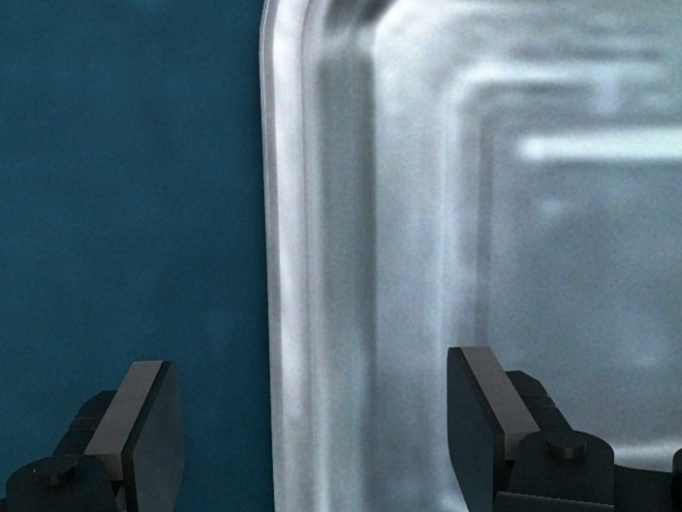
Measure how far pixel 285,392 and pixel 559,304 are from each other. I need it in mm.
67 mm

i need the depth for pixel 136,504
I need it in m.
0.121 m

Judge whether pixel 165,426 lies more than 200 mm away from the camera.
Nope

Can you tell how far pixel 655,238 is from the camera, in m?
0.202 m

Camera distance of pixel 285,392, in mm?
190 mm

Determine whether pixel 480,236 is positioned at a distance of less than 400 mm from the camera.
Yep

